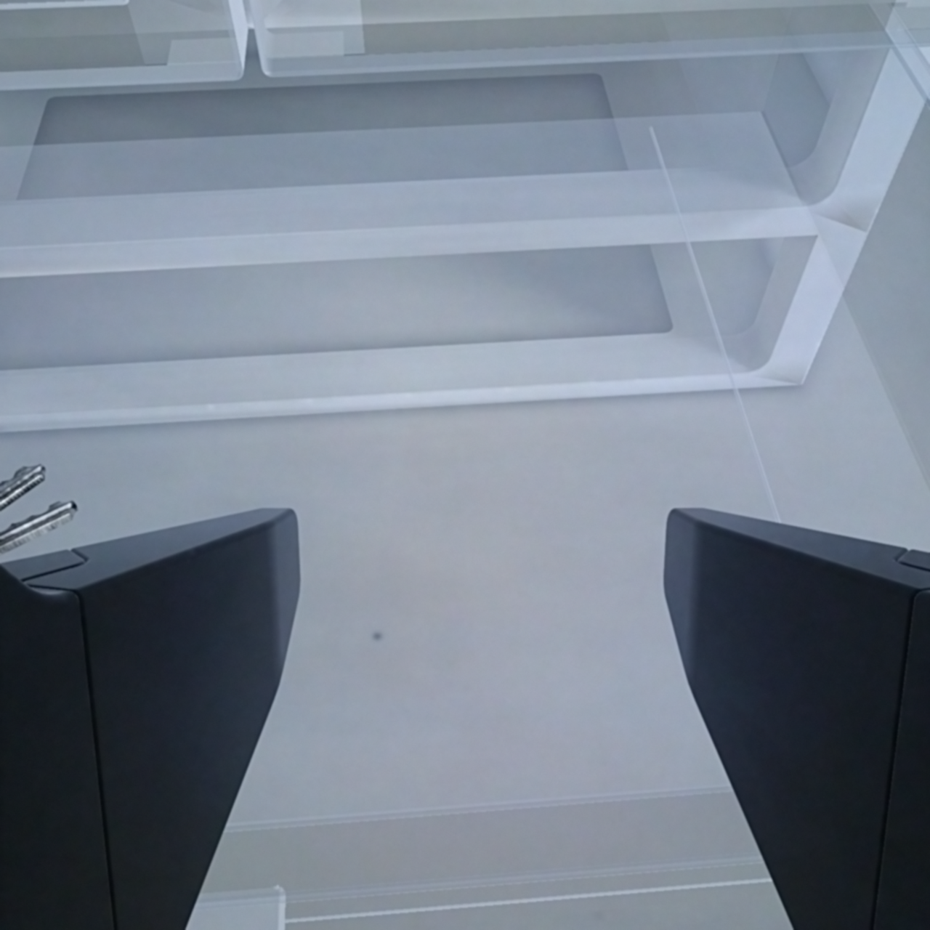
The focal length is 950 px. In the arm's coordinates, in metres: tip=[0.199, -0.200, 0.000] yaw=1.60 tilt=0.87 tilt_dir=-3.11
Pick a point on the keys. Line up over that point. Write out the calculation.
Keys: at (29, 530)
Going straight down, the gripper lands at: (475, 776)
Gap right in the image ≈ -0.096 m
Gap up in the image ≈ 0.052 m
Image right, in the arm's axes = (cos(yaw), sin(yaw)) = (cos(1.60), sin(1.60)) = (-0.029, 1.000)
Image up, in the arm's axes = (-sin(yaw), cos(yaw)) = (-1.000, -0.029)
Move = gap right × image right + gap up × image up = -0.096 × (-0.029, 1.000) + 0.052 × (-1.000, -0.029) = (-0.049, -0.098) m
Goal = tip + move = (0.199, -0.200) + (-0.049, -0.098) = (0.150, -0.298) m
Length of the move = √((-0.049)² + (-0.098)²) = 0.110 m
Already lined up (within 0.02 m)? 0.110 ≥ 0.02, so no
